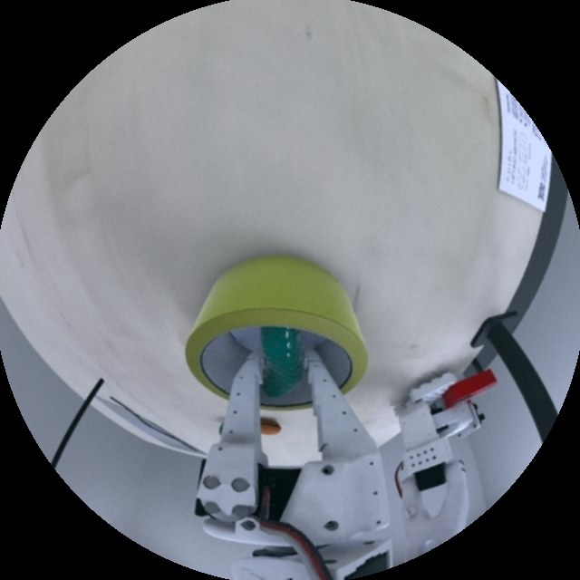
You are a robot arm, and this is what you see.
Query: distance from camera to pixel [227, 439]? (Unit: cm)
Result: 6.6 centimetres or so.
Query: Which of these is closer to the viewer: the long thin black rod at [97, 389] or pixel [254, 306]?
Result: Pixel [254, 306] is nearer the lens.
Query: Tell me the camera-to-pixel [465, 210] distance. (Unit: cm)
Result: Its depth is about 8.9 centimetres.
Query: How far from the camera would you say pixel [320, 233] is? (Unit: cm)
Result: Around 10.4 centimetres.
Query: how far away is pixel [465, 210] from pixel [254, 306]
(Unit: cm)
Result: Best guess: 13.9 centimetres.
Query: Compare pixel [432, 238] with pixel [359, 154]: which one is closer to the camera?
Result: Looks like pixel [359, 154].
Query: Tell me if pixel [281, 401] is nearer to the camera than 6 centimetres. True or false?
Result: False
